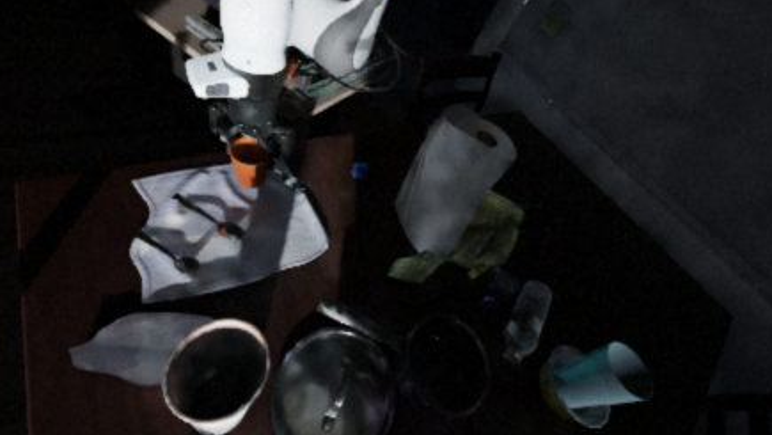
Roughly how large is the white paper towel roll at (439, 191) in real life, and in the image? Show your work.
Real size: about 31.3 cm
Edge pixels: (408, 238), (489, 120)
Size in pixels = sqrt((489 - 408)^2 + (238 - 120)^2) = 143 px
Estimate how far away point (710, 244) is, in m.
1.050
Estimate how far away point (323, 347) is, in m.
0.557
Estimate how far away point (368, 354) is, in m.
0.576
